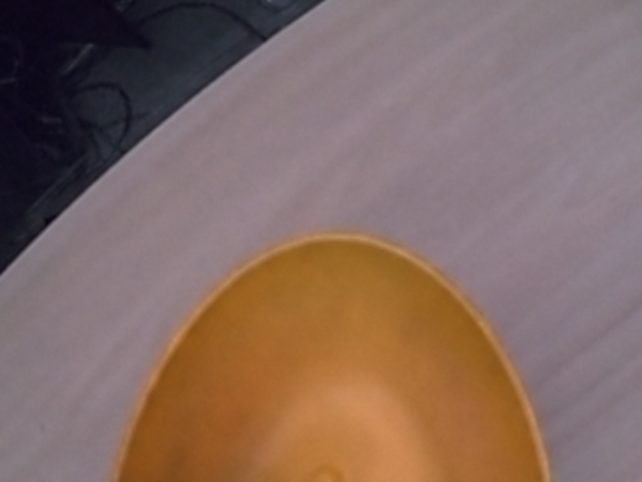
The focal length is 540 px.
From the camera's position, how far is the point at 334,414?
11.1 cm

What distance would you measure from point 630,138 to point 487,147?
0.217 ft

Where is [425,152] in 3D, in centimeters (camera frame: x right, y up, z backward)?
(4.7, 4.0, -24.2)

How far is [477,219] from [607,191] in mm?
59

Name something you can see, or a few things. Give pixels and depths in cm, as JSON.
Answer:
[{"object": "yellow bowl", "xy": [242, 405], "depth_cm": 10.7}]

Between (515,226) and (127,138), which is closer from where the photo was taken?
(515,226)

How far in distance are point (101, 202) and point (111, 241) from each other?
0.029 m

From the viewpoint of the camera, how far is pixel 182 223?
0.271 metres

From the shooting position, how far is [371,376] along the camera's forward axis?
0.364 ft

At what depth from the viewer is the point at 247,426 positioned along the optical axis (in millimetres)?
108

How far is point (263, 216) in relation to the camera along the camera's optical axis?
25.7 centimetres

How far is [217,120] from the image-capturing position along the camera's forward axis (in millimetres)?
288

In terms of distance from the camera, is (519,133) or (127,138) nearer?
(519,133)

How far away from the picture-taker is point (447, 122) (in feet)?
0.799

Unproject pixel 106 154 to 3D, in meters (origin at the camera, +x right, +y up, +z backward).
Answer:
(-0.498, 0.211, -1.202)

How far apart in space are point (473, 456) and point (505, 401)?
0.061ft

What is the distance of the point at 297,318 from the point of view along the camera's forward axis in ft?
0.349

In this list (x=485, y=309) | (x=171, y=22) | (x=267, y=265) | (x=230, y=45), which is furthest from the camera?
(x=171, y=22)
